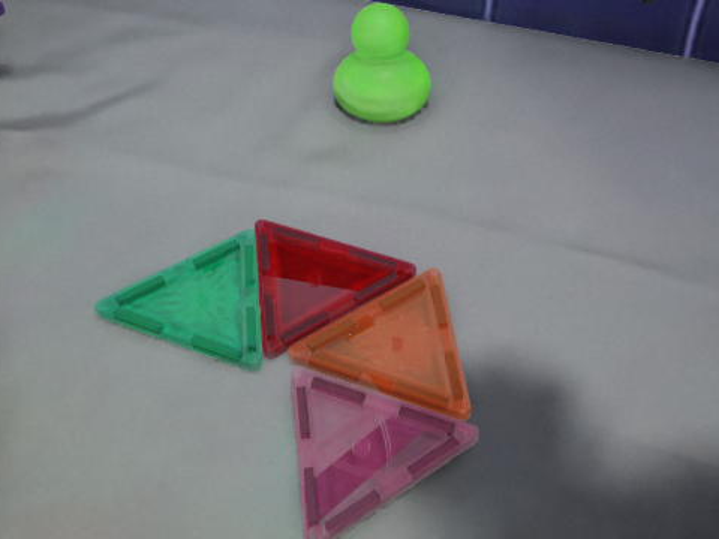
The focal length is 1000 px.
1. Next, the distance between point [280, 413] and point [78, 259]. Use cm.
About 11.8 centimetres
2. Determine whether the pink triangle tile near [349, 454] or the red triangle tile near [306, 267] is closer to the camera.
The pink triangle tile
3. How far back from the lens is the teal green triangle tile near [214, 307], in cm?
About 39.0 centimetres
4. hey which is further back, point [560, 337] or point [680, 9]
Point [680, 9]
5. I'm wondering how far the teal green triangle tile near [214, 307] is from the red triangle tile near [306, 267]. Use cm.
About 4.0 centimetres
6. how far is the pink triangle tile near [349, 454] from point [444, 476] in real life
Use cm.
About 3.3 centimetres
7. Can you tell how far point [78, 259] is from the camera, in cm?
About 41.7 centimetres
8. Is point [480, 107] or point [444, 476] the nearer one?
Point [444, 476]
